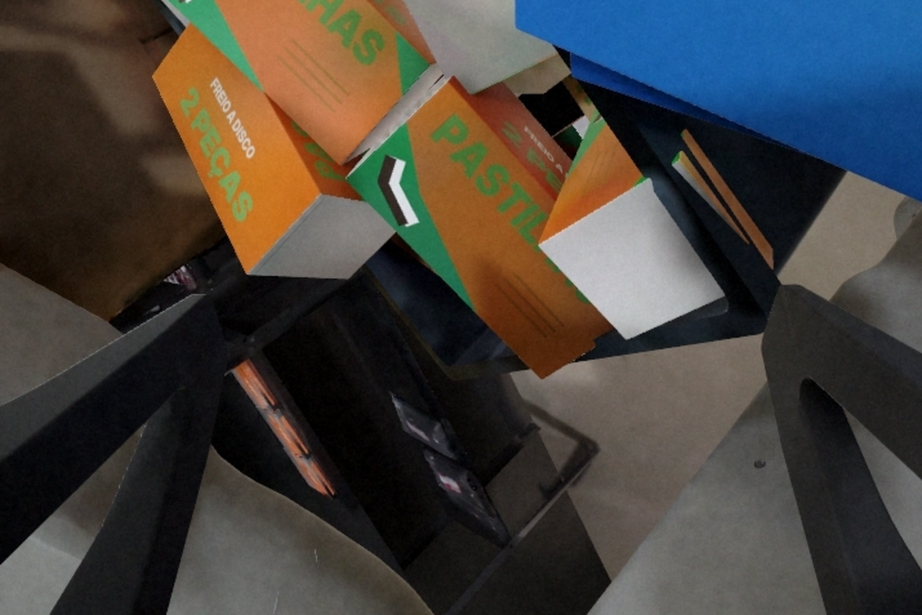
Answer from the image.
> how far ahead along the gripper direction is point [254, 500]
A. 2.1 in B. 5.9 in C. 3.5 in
C.
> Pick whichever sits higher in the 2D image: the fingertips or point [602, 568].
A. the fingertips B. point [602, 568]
A.
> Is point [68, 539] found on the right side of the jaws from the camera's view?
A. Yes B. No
B.
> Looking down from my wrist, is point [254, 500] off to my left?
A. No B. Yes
B.
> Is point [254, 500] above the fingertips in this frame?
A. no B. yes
A.
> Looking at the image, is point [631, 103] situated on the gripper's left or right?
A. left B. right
B.
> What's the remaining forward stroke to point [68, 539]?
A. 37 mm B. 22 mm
A.
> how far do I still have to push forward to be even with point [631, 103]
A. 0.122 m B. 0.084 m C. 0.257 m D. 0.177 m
B.
